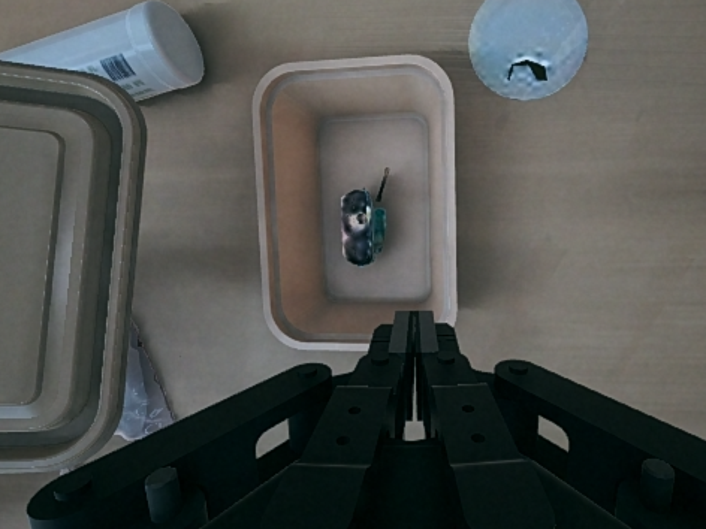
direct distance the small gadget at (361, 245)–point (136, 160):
0.125 m.
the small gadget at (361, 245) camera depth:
0.274 m.
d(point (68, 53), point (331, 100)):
0.165 m.
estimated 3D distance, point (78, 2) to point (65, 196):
0.232 m.
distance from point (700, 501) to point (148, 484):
0.093 m.
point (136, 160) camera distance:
0.214 m.
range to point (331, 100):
0.283 m.
